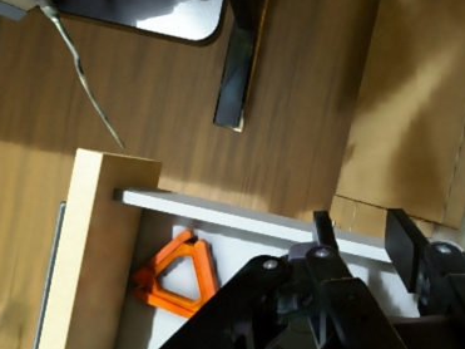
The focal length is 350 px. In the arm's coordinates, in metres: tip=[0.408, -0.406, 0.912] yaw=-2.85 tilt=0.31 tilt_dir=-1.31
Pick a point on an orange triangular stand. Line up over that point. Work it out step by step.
Orange triangular stand: pixel (153, 291)
Going straight down, the gripper lands at: (294, 187)
Gap right in the picture ≈ -0.159 m
Gap up in the picture ≈ -0.074 m
Picture right, in the arm's axes = (cos(yaw), sin(yaw)) = (cos(-2.85), sin(-2.85)) = (-0.958, -0.287)
Picture up, in the arm's axes = (-sin(yaw), cos(yaw)) = (0.287, -0.958)
Move = gap right × picture right + gap up × picture up = -0.159 × (-0.958, -0.287) + (-0.074) × (0.287, -0.958) = (0.131, 0.117) m
Target = tip + move = (0.408, -0.406) + (0.131, 0.117) = (0.539, -0.289) m
Distance to move = √(0.131² + 0.117²) = 0.176 m
Lined up before the move (within 0.02 m)? 0.176 ≥ 0.02, so no
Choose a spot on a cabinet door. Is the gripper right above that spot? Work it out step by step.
Cabinet door: pixel (401, 171)
Going straight down, the gripper lands at: (294, 187)
Gap right in the picture ≈ 0.120 m
Gap up in the picture ≈ 0.030 m
Picture right, in the arm's axes = (cos(yaw), sin(yaw)) = (cos(-2.85), sin(-2.85)) = (-0.958, -0.287)
Picture up, in the arm's axes = (-sin(yaw), cos(yaw)) = (0.287, -0.958)
Move = gap right × picture right + gap up × picture up = 0.120 × (-0.958, -0.287) + 0.030 × (0.287, -0.958) = (-0.106, -0.063) m
Target = tip + move = (0.408, -0.406) + (-0.106, -0.063) = (0.302, -0.469) m
Distance to move = √((-0.106)² + (-0.063)²) = 0.123 m
Lined up (within 0.02 m)? 0.123 ≥ 0.02, so no
